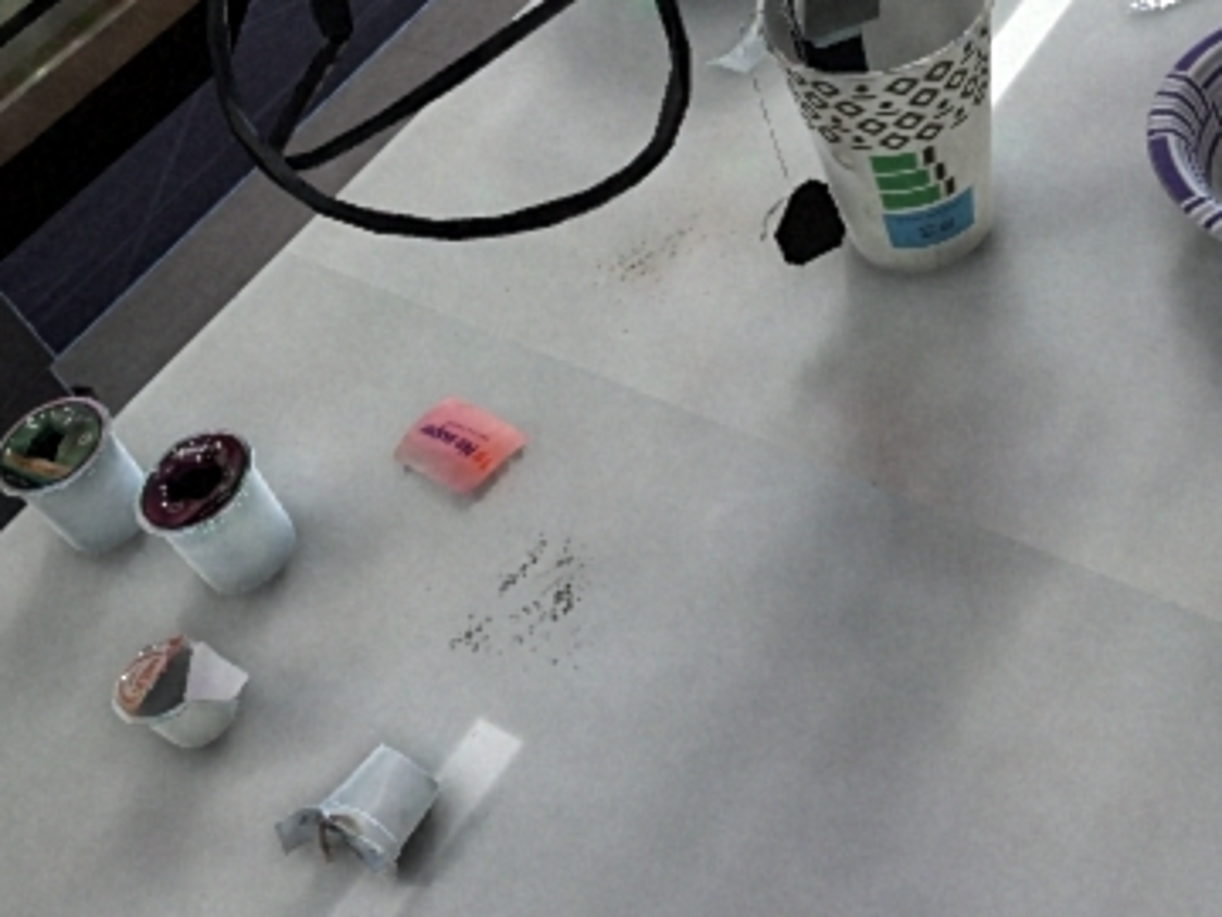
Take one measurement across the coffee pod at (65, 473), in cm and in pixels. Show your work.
Physical size ≈ 6.1 cm
Edge pixels: (30, 411), (108, 549)
Size in pixels = √((108 − 30)² + (549 − 411)²) = 159 px
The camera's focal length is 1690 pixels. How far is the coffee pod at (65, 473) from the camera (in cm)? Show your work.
Depth = focal length × physical size / size in pixels = 1690 × 6.1 / 159 = 64.8 cm
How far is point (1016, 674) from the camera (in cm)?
55.0
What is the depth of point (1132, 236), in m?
0.667
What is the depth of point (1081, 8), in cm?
76.4
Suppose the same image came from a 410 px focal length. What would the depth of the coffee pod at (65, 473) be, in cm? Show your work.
Depth = focal length × physical size / size in pixels = 410 × 6.1 / 159 = 15.7 cm
